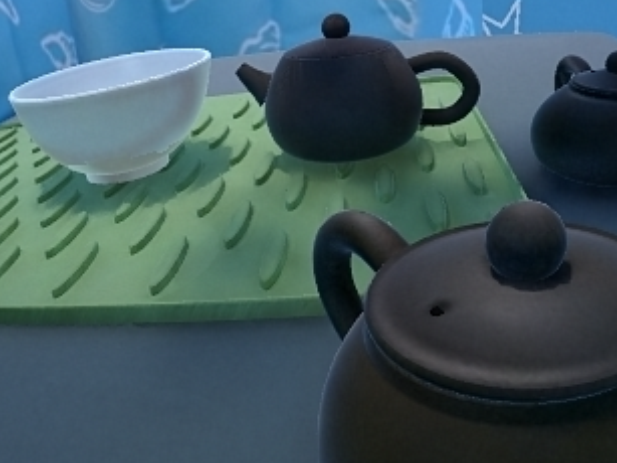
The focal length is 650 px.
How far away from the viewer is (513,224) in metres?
0.093

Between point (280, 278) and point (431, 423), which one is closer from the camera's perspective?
point (431, 423)

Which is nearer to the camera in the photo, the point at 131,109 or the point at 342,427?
the point at 342,427

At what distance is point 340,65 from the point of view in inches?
11.34

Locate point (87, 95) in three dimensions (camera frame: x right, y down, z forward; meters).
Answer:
(-0.101, -0.060, 0.279)

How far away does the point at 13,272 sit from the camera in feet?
0.828

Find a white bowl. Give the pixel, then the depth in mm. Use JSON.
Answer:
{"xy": [85, 113], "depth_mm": 284}

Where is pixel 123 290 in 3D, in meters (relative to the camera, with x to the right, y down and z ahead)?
(-0.067, 0.022, 0.228)

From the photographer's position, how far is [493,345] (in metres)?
0.087

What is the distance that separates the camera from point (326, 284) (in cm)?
15.2

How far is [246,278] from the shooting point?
226 millimetres

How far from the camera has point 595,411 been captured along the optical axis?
0.079 m

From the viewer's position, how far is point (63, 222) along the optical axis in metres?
0.297

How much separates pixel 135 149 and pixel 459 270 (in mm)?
236

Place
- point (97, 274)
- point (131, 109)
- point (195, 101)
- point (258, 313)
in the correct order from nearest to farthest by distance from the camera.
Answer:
1. point (258, 313)
2. point (97, 274)
3. point (131, 109)
4. point (195, 101)

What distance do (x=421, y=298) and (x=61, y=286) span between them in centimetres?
17.1

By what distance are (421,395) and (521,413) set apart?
0.015 meters

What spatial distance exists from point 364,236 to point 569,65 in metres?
0.225
